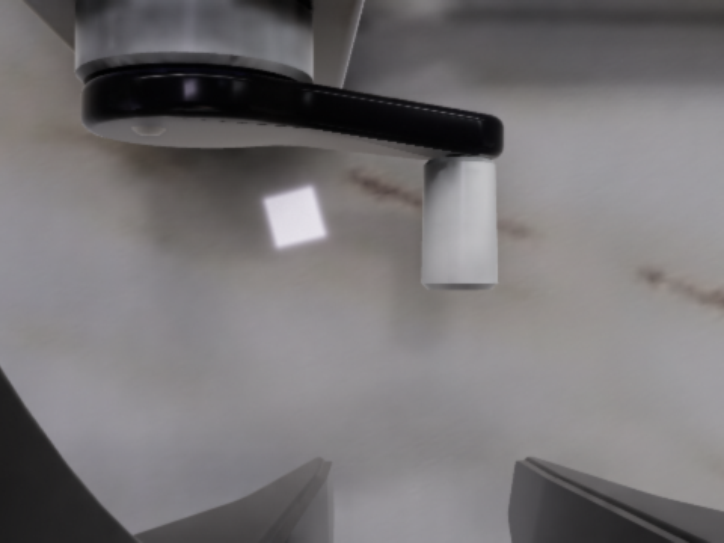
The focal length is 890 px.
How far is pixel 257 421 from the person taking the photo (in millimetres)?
168

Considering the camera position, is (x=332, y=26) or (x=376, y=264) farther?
(x=376, y=264)

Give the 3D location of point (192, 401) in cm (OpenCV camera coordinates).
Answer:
(-3.2, 2.4, 16.7)

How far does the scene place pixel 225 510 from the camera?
0.07 metres

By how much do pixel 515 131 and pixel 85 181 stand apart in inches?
3.29

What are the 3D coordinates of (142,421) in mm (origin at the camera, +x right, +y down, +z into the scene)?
(-41, 28, 166)

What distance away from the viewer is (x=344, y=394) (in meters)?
0.17

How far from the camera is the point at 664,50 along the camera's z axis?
179mm

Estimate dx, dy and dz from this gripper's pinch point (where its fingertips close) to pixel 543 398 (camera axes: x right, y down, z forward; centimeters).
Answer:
(2.7, -0.4, 5.2)

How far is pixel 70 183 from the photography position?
6.66 inches

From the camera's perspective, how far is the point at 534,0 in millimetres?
178

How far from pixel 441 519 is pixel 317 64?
87 mm

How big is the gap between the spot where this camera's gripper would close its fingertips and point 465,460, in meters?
0.05

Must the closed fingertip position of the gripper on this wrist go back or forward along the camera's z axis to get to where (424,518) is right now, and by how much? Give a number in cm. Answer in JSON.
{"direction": "forward", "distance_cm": 4.9}

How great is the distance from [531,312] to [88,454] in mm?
88

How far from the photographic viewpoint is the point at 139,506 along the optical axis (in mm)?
165

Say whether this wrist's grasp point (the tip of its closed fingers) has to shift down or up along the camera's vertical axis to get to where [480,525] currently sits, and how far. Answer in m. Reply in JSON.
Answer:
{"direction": "down", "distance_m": 0.020}

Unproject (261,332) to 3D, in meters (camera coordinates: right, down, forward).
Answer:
(-0.019, 0.012, 0.169)

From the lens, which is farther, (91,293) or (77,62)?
(91,293)

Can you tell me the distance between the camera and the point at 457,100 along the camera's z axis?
0.18m

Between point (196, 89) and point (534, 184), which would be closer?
point (196, 89)

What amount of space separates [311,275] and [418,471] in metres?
0.04

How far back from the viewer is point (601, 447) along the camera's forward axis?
17.2 cm

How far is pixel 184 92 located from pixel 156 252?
0.07 meters

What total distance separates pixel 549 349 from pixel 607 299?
0.049 ft
